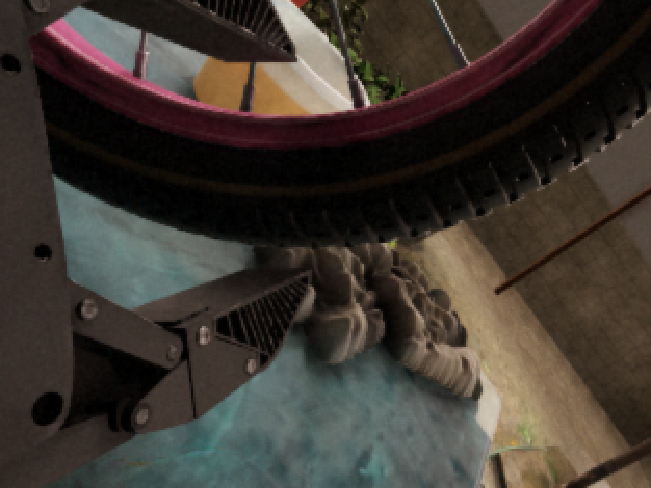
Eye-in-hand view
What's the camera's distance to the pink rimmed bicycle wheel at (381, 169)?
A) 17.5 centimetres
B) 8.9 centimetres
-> A
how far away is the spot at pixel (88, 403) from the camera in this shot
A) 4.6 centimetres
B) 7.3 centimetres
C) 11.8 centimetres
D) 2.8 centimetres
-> C
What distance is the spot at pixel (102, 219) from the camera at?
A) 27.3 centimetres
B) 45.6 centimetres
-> A
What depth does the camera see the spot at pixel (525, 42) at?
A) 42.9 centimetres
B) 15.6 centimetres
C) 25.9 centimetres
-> B
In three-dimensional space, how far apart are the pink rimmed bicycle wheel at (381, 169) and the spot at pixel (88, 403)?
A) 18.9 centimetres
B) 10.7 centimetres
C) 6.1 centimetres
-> B
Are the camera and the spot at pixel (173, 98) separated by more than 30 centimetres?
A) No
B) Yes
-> A
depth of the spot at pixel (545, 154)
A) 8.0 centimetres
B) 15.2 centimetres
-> B
